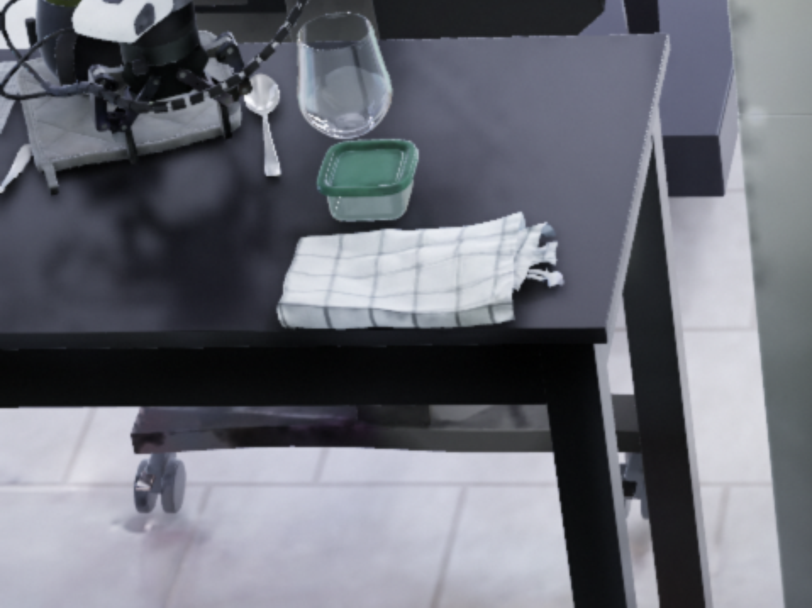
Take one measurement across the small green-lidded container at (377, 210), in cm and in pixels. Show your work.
True span ≈ 7.2 cm
Edge pixels: (332, 213), (408, 198)
Span in the image = √((408 - 332)² + (213 - 198)²) = 77 px
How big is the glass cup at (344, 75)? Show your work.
True span ≈ 12.2 cm
Edge pixels: (344, 11), (344, 138)
Span in the image = 138 - 11 = 127 px
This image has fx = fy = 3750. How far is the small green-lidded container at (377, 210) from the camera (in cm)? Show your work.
Depth = focal length · true span / span in the image = 3750 · 7.2 / 77 = 350.6 cm
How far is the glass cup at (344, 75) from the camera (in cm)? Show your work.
Depth = focal length · true span / span in the image = 3750 · 12.2 / 127 = 360.2 cm
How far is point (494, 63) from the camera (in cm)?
367.8
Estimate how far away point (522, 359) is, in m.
3.33
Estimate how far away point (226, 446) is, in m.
4.28
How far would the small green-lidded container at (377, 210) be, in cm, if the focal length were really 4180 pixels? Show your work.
Depth = focal length · true span / span in the image = 4180 · 7.2 / 77 = 390.9 cm
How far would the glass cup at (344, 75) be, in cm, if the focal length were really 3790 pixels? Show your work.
Depth = focal length · true span / span in the image = 3790 · 12.2 / 127 = 364.1 cm
